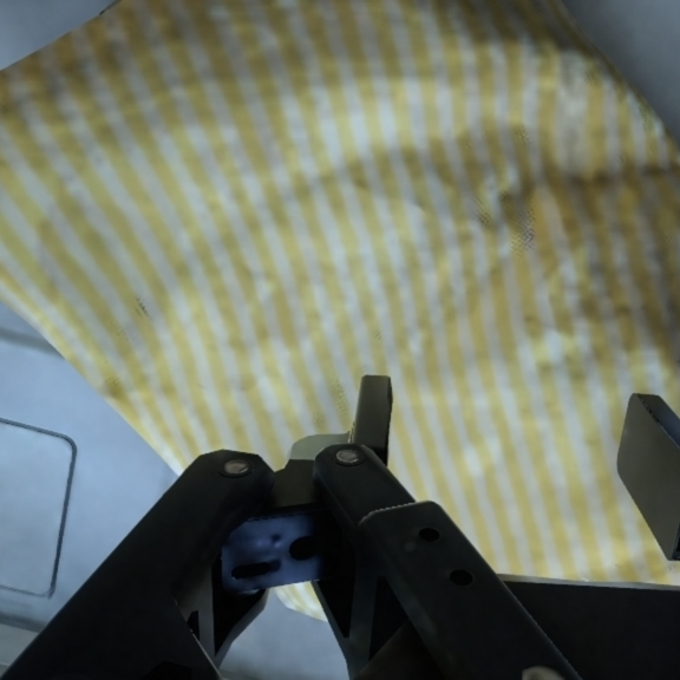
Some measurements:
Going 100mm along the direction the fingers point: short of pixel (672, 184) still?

no

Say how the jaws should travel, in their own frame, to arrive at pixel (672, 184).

right by 56mm, then up by 49mm, then forward by 54mm

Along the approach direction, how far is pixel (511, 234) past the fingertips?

~43mm

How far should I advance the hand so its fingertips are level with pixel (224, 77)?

~22mm

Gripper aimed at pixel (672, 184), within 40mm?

no

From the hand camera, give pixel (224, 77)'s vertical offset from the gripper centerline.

up by 79mm

